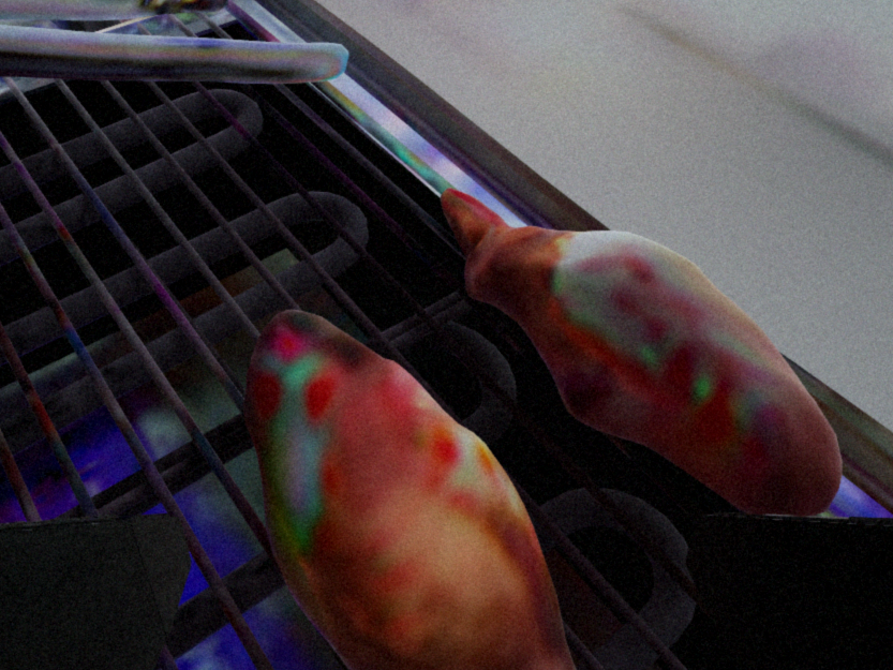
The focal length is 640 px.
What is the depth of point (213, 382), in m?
0.412
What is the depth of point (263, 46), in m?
0.253
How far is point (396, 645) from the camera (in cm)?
13.4
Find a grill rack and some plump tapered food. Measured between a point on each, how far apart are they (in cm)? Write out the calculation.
Grill rack: at (181, 464), depth ≈ 19.3 cm
Plump tapered food: at (355, 434), depth ≈ 15.0 cm
Difference across the image ≈ 5.7 cm
Depth difference = 19.3 - 15.0 = 4.3 cm
Distance = √(difference across the image² + depth difference²) = √(5.7² + 4.3²) = 7.1 cm
